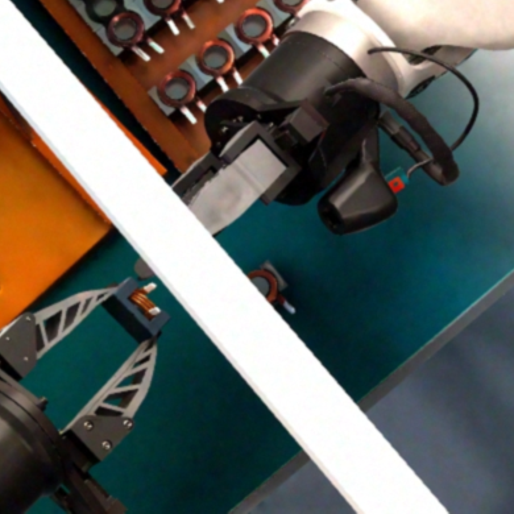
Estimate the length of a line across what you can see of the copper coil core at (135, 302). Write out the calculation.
Actual span ≈ 3.3 cm
Opposite edges: (118, 285), (160, 328)
Apparent span = √((160 - 118)² + (328 - 285)²) = 60 px
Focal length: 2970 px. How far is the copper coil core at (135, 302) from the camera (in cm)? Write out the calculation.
Depth = focal length × actual span / apparent span = 2970 × 3.3 / 60 = 163.3 cm
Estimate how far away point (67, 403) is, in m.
1.916
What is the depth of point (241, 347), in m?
1.070
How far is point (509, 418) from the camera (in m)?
2.636
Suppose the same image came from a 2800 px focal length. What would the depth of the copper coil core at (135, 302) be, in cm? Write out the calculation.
Depth = focal length × actual span / apparent span = 2800 × 3.3 / 60 = 154.0 cm
